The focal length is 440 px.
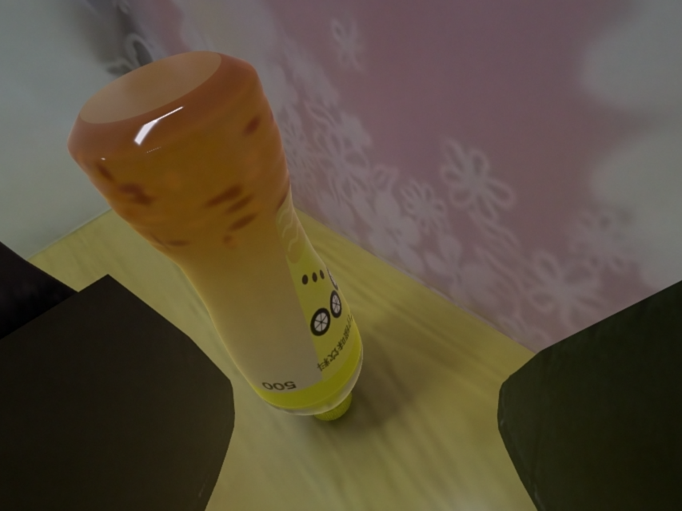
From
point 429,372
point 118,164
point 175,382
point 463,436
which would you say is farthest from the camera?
point 429,372

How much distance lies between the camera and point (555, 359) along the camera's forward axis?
2.60 inches

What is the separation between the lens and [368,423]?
276mm

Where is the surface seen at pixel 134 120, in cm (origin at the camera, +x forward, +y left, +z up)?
(12.5, 5.9, 3.9)

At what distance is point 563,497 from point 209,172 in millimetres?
118

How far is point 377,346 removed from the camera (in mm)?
314

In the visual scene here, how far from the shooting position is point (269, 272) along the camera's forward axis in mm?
174

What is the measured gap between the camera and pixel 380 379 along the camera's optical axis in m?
0.295

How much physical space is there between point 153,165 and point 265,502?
0.711 ft

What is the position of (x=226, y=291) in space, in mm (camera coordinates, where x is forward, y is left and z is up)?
(175, 46, -15)

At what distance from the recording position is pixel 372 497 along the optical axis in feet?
0.805

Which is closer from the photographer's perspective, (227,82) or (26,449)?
(26,449)

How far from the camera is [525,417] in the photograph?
78 millimetres

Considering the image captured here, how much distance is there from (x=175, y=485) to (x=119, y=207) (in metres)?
0.105

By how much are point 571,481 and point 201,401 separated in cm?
5.8

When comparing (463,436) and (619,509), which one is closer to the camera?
(619,509)

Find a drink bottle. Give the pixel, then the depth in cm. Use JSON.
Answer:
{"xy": [178, 181], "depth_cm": 13.1}

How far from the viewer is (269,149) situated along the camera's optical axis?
0.149 meters
